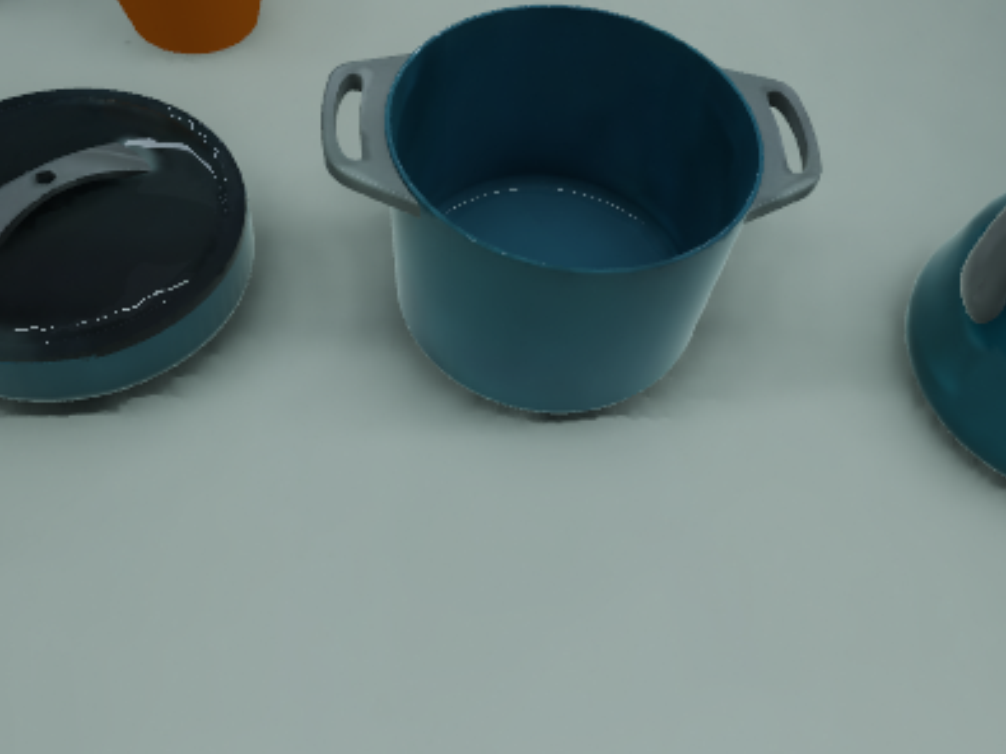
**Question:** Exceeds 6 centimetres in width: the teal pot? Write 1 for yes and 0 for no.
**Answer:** 1

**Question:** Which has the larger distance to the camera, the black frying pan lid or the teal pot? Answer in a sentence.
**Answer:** Of the black frying pan lid and the teal pot, the one with the larger depth is the teal pot.

